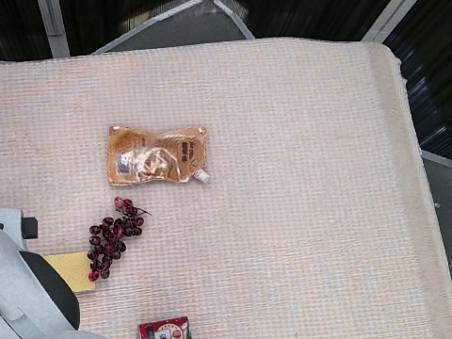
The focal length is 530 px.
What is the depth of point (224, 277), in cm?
96.1
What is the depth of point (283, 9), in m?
1.602
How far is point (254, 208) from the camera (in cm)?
99.9
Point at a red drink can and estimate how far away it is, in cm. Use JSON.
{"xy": [154, 335], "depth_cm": 87.4}
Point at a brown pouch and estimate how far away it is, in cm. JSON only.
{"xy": [184, 150], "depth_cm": 99.1}
